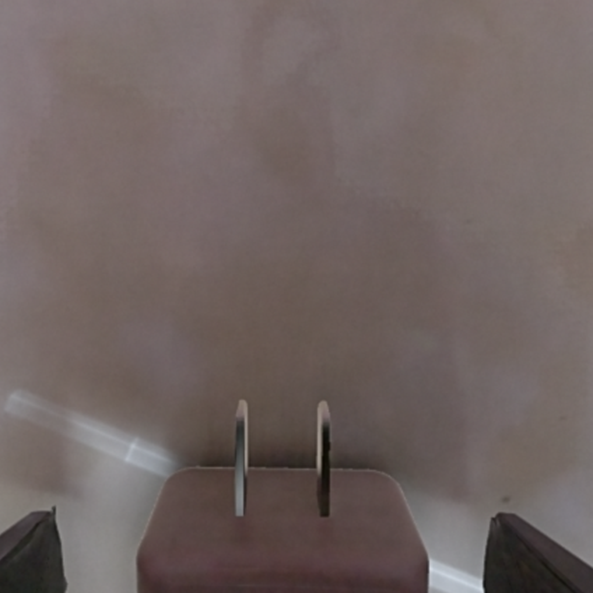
What's the camera's distance to the spot at pixel x=279, y=523? Answer in centimetres. Roughly is fine. Tell me briefly.
Answer:
Roughly 9 centimeters.
From this vantage point, how far off is the spot at pixel x=266, y=127? Answer in centimetres. Roughly is fine. Tell me briefly.
Answer:
Somewhere near 9 centimeters.
Give me the depth of the spot at pixel x=488, y=572. Answer in centimetres. Roughly is fine. Tell me briefly.
Answer:
9 centimeters.
